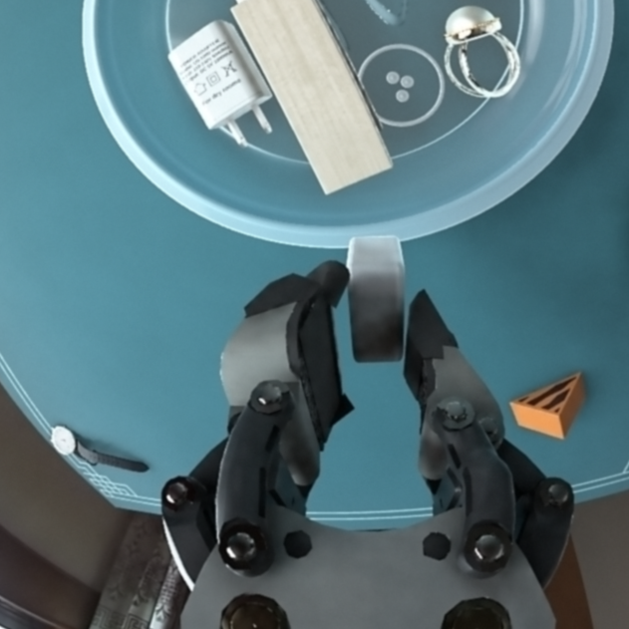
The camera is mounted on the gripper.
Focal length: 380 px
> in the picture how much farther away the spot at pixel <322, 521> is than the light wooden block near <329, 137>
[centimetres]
24.4
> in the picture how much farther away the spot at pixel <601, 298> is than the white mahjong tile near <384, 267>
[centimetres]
7.3
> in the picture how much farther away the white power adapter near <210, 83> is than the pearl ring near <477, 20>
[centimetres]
3.2
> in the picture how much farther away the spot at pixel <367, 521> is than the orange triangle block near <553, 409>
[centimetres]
15.6
